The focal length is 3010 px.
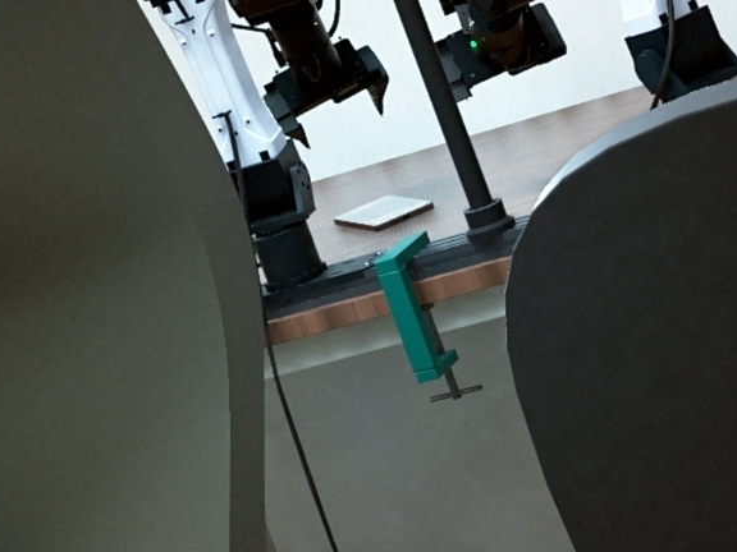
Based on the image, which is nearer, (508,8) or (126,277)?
(126,277)

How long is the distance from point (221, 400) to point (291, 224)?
2.872ft

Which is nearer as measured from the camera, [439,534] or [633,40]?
[633,40]

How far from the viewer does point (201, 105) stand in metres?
4.099

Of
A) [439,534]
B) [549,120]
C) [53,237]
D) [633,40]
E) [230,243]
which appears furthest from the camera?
[439,534]

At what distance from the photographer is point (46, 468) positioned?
2.190m

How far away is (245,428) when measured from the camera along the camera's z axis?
235.4 cm

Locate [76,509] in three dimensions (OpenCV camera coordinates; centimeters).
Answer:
(-21.4, 17.1, 220.2)

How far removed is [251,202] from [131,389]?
3.120 feet

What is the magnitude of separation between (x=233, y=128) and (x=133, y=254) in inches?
34.99

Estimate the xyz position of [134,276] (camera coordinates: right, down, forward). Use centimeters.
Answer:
(-17.8, 0.0, 229.9)

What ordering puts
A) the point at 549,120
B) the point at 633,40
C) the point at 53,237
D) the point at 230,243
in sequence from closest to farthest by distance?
the point at 53,237
the point at 230,243
the point at 633,40
the point at 549,120

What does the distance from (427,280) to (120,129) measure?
86.2 centimetres

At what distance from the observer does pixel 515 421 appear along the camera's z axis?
407.6 cm

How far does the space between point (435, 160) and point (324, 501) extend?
60.1 centimetres

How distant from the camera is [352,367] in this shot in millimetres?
4139

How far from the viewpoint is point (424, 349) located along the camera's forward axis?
122.36 inches

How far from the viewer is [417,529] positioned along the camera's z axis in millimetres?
4181

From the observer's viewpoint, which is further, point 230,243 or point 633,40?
point 633,40

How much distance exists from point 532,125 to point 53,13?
166.4 cm

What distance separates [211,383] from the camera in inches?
91.75

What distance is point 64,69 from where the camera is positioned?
2255mm

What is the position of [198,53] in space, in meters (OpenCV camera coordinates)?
(-0.178, -0.234, 3.154)
